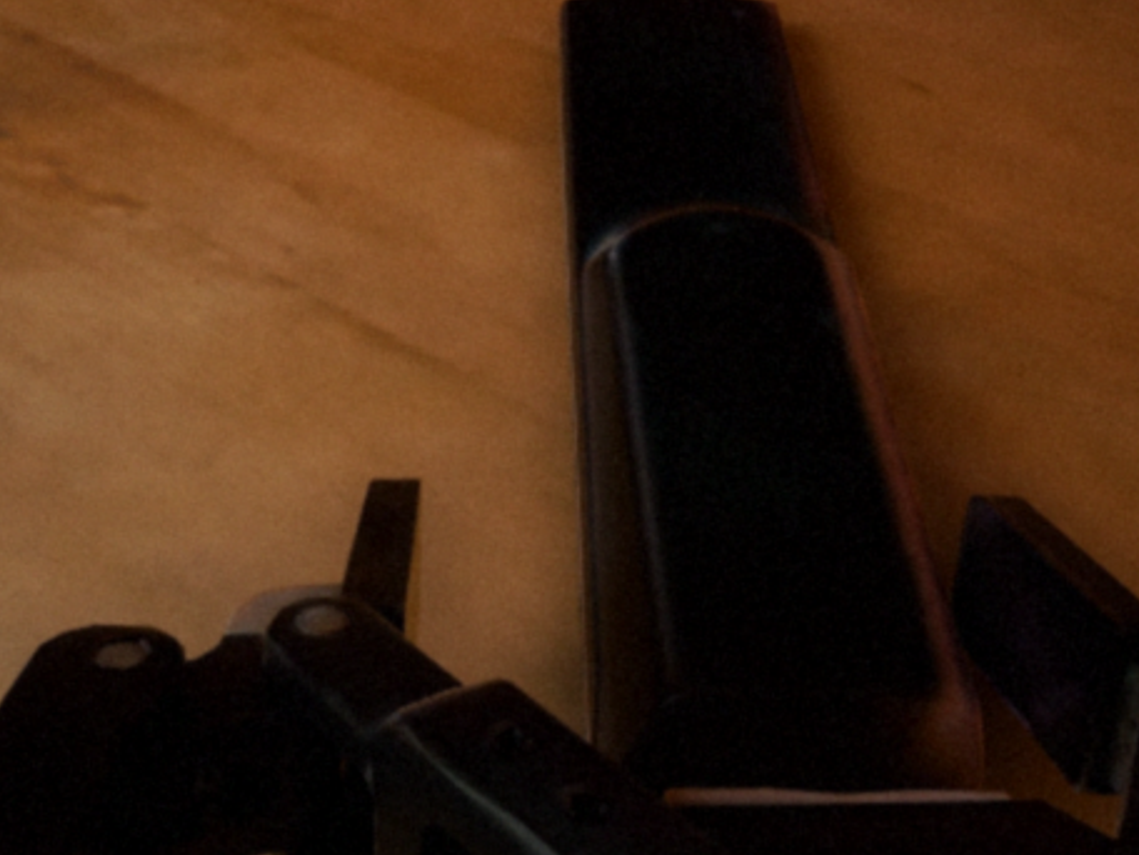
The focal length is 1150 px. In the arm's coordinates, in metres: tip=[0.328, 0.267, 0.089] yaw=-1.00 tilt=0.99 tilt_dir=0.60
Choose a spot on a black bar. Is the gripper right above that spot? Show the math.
Black bar: at (678, 316)
Spot straight below the gripper: (663, 566)
Error right in the picture ≈ 0.004 m
Error up in the picture ≈ 0.036 m
Picture right, in the arm's axes = (cos(yaw), sin(yaw)) = (cos(-1.00), sin(-1.00)) = (0.540, -0.841)
Picture up, in the arm's axes = (-sin(yaw), cos(yaw)) = (0.841, 0.540)
Move = error right · picture right + error up · picture up = 0.004 · (0.540, -0.841) + 0.036 · (0.841, 0.540) = (0.032, 0.016) m
Goal = tip + move = (0.328, 0.267) + (0.032, 0.016) = (0.360, 0.283) m
Length of the move = √(0.032² + 0.016²) = 0.036 m
Lined up (within 0.02 m)? 0.036 ≥ 0.02, so no
